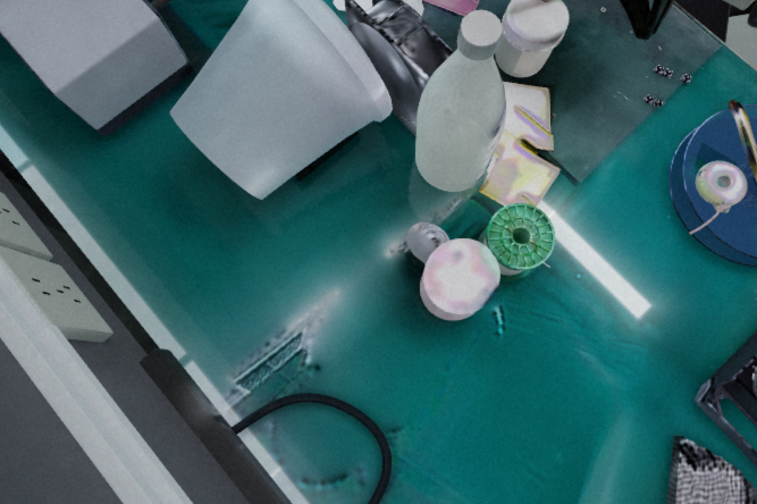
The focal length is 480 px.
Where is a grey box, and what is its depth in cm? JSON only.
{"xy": [111, 64], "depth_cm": 47.4}
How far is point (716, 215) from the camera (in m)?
0.496
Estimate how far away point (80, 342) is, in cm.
39.9
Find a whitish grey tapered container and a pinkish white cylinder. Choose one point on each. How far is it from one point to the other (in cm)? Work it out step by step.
Whitish grey tapered container: at (304, 99), depth ≈ 42.0 cm
Pinkish white cylinder: at (459, 282), depth ≈ 45.3 cm
Gap across the image ≈ 21.2 cm
Depth gap = 45.3 - 42.0 = 3.3 cm
Straight-line distance = √(gap across the image² + depth gap²) = √(21.2² + 3.3²) = 21.5 cm
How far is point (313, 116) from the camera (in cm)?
43.2
